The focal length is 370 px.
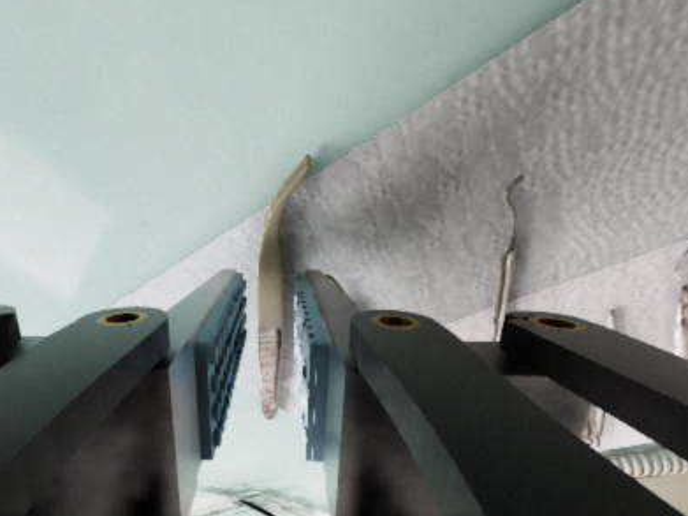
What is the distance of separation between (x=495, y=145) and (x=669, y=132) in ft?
0.131

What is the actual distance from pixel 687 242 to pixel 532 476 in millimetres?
149

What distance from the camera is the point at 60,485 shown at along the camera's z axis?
3.7 cm

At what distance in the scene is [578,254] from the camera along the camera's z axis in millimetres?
137

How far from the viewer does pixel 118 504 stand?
0.038 metres

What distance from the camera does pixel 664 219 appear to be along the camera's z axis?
0.430 ft

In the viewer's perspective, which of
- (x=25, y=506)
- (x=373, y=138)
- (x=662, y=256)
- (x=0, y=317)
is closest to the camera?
(x=25, y=506)

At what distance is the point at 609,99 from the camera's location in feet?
0.337

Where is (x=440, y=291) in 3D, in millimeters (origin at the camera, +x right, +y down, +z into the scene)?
(32, 15, 142)

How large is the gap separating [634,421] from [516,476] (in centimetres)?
2.1

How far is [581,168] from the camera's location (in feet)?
0.375

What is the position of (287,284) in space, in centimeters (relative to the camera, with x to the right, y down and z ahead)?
(-2.2, 1.1, 12.9)

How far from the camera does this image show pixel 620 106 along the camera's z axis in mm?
104

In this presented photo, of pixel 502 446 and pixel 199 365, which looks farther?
pixel 199 365

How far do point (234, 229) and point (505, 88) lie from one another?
74 millimetres

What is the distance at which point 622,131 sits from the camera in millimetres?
109

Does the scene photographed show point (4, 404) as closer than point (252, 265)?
Yes
